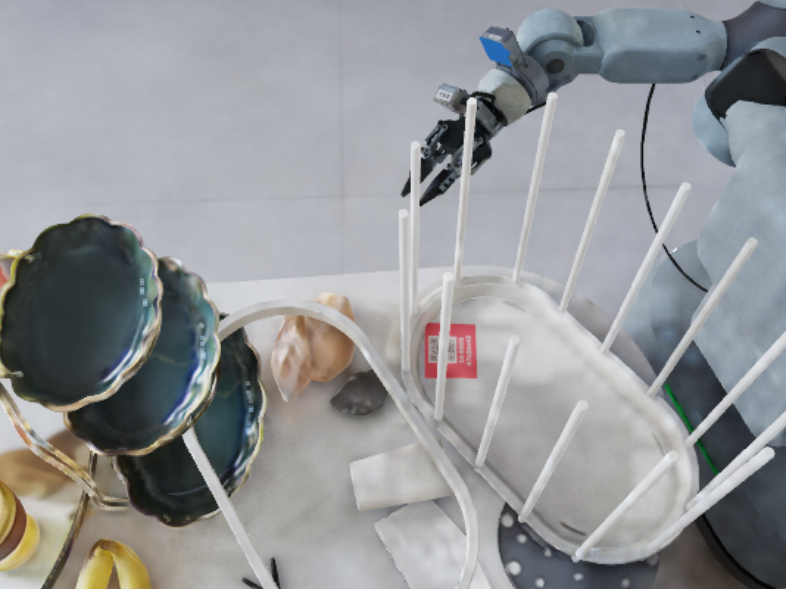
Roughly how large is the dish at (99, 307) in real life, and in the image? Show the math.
True span ≈ 19.2 cm
Opposite edges: (37, 403), (117, 221)
Span in the image = √((117 − 37)² + (403 − 221)²) = 199 px
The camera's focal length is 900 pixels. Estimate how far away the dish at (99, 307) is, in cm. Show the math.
Distance from the camera = focal length × true span ÷ span in the image = 900 × 19.2 ÷ 199 = 86.8 cm
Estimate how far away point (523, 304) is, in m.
1.258
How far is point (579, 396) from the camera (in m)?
1.196
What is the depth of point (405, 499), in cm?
108.0
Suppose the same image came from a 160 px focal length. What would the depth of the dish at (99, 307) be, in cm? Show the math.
Distance from the camera = focal length × true span ÷ span in the image = 160 × 19.2 ÷ 199 = 15.4 cm
